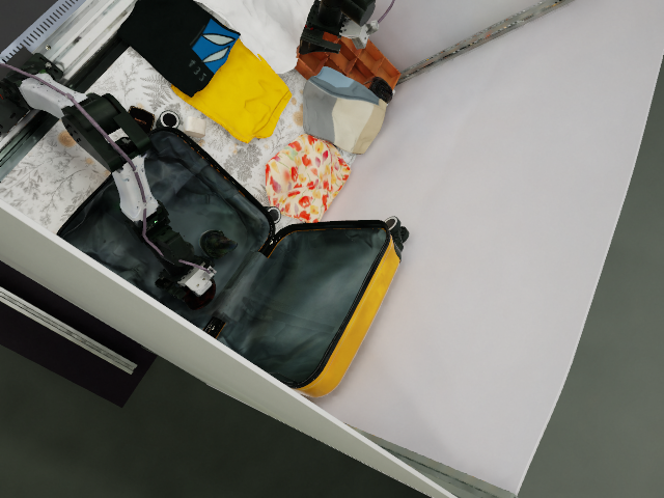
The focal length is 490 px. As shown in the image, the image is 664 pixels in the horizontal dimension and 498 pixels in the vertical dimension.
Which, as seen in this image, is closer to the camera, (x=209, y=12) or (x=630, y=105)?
(x=630, y=105)

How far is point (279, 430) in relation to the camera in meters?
2.288

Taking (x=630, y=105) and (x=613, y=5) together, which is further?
(x=613, y=5)

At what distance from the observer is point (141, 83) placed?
1.268 m

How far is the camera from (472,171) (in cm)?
114.0

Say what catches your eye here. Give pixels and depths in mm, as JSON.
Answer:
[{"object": "yellow folded shirt", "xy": [256, 93], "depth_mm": 1434}, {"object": "black folded shirt", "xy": [192, 36], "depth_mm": 1334}, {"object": "orange floral cloth", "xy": [321, 178], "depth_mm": 1541}]

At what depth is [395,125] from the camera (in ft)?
5.194

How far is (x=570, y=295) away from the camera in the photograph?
0.752 meters

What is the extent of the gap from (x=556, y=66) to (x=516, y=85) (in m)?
0.102

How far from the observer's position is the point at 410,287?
104.6cm

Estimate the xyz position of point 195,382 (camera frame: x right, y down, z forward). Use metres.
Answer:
(-0.578, 0.565, 2.075)

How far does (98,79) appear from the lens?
120.9 centimetres

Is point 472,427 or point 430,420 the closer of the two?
point 472,427

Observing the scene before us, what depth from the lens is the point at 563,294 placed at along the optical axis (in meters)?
0.761

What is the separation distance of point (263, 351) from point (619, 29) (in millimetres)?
1056

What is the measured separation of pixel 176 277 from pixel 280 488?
1545 millimetres

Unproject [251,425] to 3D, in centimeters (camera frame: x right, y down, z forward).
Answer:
(-36.3, 79.8, 221.0)

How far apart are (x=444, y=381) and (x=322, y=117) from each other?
101.0 cm
